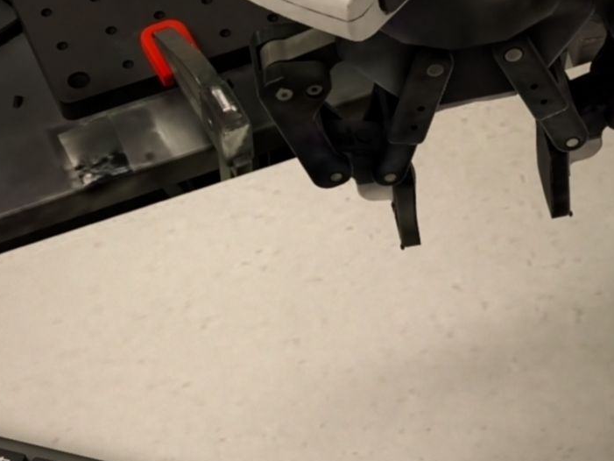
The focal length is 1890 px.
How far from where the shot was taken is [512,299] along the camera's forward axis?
0.806m

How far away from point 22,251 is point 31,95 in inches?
4.93

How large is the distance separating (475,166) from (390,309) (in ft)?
0.289

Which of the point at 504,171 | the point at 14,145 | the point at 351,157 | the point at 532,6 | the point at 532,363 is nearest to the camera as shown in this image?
the point at 532,6

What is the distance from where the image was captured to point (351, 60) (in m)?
0.601

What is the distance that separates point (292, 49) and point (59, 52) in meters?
0.345

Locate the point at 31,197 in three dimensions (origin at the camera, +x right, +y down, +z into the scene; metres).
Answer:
(-0.130, -0.015, 0.890)

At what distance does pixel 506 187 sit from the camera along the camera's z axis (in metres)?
0.844

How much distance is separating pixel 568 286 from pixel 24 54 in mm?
311

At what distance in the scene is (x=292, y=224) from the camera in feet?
2.741

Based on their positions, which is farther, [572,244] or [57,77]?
[57,77]

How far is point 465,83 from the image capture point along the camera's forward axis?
0.616 meters

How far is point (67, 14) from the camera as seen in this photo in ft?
3.108

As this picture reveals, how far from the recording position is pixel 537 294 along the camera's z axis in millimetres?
807

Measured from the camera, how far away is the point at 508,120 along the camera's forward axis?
86.9 centimetres

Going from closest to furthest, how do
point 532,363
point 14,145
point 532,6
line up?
point 532,6 → point 532,363 → point 14,145

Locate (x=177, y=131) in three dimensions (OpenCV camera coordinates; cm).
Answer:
(-6.2, -4.8, 91.2)

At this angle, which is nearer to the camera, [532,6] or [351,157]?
[532,6]

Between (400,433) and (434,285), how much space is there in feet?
0.250

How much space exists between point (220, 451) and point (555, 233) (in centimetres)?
18.0

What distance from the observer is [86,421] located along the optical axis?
2.545ft

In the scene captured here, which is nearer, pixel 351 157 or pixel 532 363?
pixel 351 157

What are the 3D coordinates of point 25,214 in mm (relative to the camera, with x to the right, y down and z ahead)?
(-132, -8, 889)
